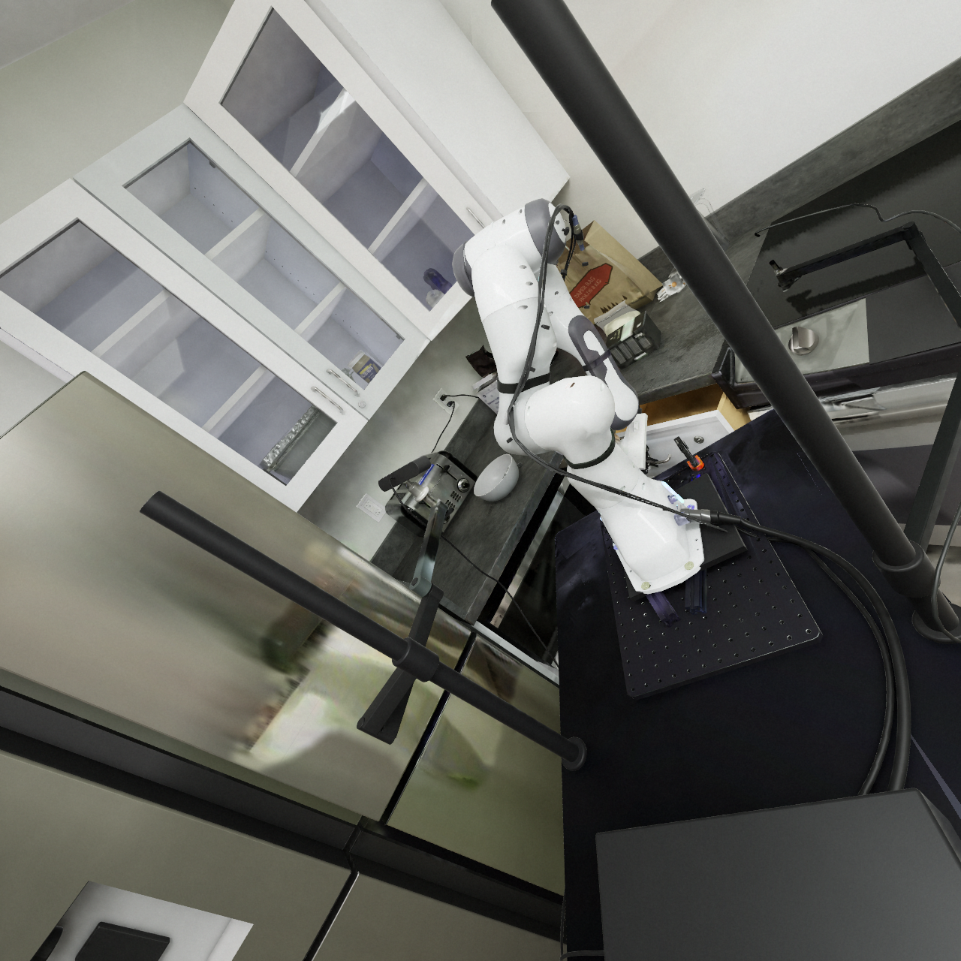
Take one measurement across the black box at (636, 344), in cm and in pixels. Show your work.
True size ≈ 11.8 cm
Edge pixels: (623, 325), (644, 356)
Size in the image = √((644 - 623)² + (356 - 325)²) = 37 px
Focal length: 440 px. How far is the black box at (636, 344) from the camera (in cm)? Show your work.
Depth = focal length × true size / size in the image = 440 × 11.8 / 37 = 140.3 cm
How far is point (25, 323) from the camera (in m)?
0.979
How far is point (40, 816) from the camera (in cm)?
63.5
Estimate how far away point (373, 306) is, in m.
1.395
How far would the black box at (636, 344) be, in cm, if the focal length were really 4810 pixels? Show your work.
Depth = focal length × true size / size in the image = 4810 × 11.8 / 37 = 1534.0 cm
